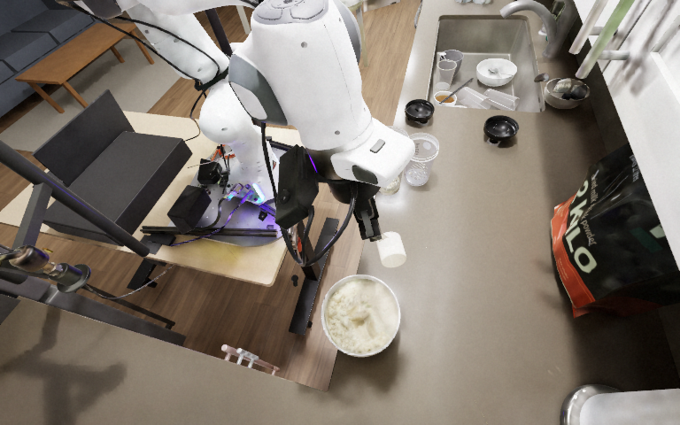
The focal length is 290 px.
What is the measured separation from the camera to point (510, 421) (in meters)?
0.527

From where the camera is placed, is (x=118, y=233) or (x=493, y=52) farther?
(x=493, y=52)

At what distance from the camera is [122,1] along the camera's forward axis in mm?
478

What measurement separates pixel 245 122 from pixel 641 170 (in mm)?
726

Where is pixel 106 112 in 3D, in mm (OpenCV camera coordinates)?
(-917, -392, 1137)

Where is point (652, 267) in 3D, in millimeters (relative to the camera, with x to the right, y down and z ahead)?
(482, 85, 446)

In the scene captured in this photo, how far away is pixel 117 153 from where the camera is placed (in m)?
1.147

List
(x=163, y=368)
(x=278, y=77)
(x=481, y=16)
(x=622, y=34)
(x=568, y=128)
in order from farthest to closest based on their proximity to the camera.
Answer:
1. (x=481, y=16)
2. (x=568, y=128)
3. (x=163, y=368)
4. (x=622, y=34)
5. (x=278, y=77)

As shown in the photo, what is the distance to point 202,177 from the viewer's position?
42.90 inches

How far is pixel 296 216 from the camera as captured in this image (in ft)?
1.120

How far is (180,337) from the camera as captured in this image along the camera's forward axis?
1486 mm

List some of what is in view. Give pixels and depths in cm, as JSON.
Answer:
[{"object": "scoop", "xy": [390, 257], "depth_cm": 49.4}, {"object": "laptop", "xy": [68, 154], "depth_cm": 103.8}, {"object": "powder", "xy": [365, 302], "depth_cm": 61.7}]

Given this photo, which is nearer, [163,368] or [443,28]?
[163,368]

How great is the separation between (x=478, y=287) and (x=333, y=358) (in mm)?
1036

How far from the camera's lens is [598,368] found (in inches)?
21.92

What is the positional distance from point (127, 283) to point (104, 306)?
896 millimetres

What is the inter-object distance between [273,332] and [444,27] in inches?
72.15

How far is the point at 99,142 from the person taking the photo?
3.756 feet
